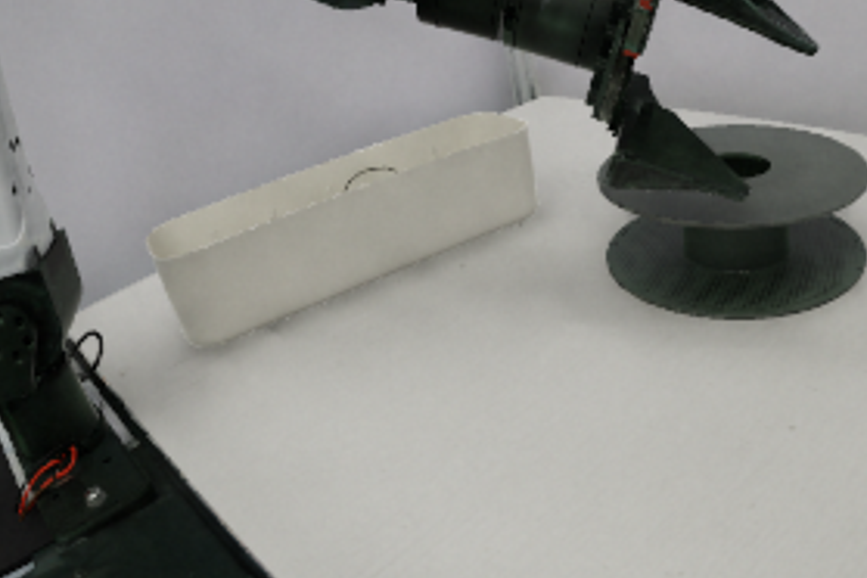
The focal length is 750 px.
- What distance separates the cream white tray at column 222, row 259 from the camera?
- In this image, the depth of the cream white tray at column 222, row 259 is roughly 54.1 cm.
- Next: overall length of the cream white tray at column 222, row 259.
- The overall length of the cream white tray at column 222, row 259 works out to 32.0 cm.
